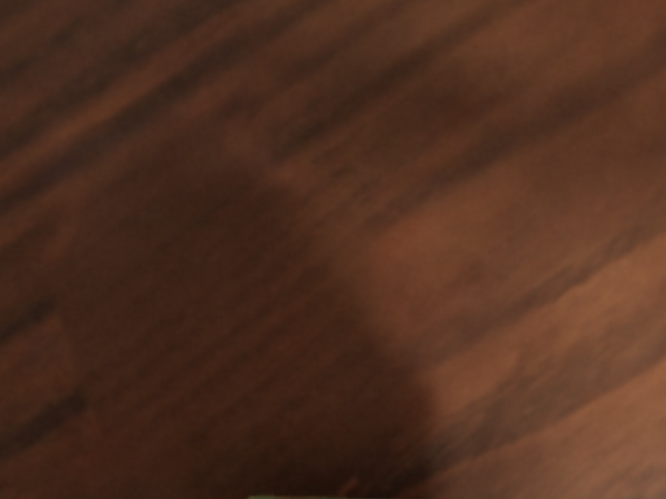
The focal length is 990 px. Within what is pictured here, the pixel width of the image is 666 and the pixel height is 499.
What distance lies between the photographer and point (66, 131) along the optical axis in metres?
0.126

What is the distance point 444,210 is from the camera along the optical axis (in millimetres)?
123

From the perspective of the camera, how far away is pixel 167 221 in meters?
0.125

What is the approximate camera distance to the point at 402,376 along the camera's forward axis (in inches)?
4.79

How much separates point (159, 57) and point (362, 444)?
0.178ft

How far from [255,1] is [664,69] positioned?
0.052 m

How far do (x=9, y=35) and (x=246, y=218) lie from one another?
0.122 feet

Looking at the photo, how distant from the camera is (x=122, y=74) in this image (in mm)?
126

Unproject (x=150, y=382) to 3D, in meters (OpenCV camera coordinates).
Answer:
(-0.022, 0.016, 0.124)

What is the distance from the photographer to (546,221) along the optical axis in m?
0.122

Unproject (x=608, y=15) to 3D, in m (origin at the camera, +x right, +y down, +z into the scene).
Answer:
(0.035, -0.030, 0.123)

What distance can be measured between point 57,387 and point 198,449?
0.062 feet

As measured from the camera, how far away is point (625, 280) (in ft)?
0.397

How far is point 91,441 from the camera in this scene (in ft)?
0.405

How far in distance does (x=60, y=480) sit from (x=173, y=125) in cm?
4.6

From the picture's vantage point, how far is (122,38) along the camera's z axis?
0.127m

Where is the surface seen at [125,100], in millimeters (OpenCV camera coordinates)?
(-26, -19, 126)

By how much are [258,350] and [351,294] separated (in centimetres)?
1.3
